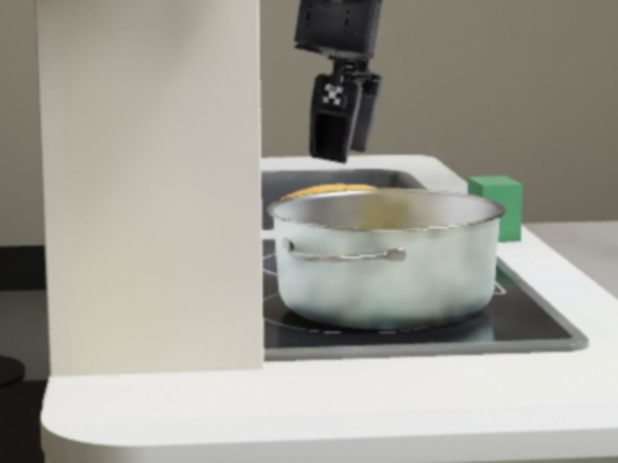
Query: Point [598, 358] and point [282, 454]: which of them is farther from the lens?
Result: Point [598, 358].
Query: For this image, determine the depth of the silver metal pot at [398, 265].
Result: 70.3 cm.
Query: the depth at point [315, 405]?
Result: 61.4 cm.
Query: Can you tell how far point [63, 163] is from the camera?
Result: 64.2 cm.
